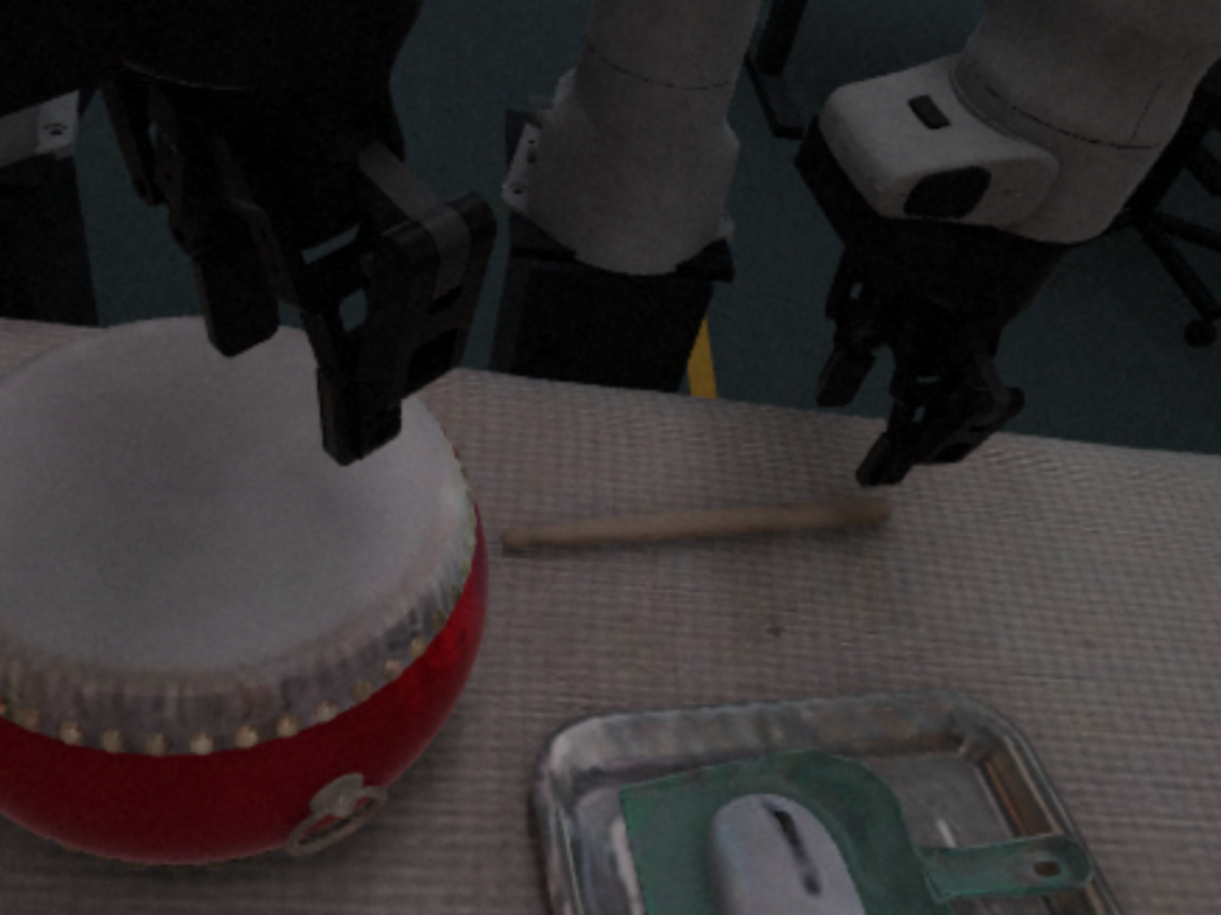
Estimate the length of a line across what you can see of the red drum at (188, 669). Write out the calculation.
True size ≈ 22.9 cm
Opposite edges: (188, 317), (188, 870)
Size in the image = 870 - 317 = 553 px
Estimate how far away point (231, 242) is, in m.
0.309
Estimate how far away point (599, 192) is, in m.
0.759
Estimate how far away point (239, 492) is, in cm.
41.2
